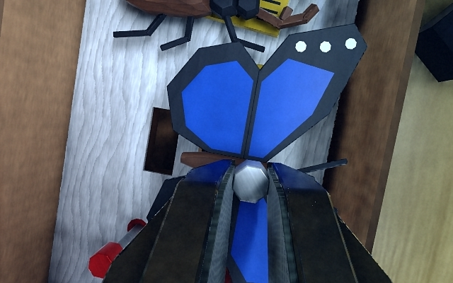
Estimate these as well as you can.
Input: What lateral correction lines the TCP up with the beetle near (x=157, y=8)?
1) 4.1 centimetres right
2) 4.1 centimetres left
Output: 2
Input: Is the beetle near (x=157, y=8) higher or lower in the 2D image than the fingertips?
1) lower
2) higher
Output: 2
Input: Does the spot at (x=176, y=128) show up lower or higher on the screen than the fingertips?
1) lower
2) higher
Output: 2
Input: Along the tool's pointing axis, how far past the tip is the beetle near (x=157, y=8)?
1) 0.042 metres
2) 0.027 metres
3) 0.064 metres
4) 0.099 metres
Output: 3
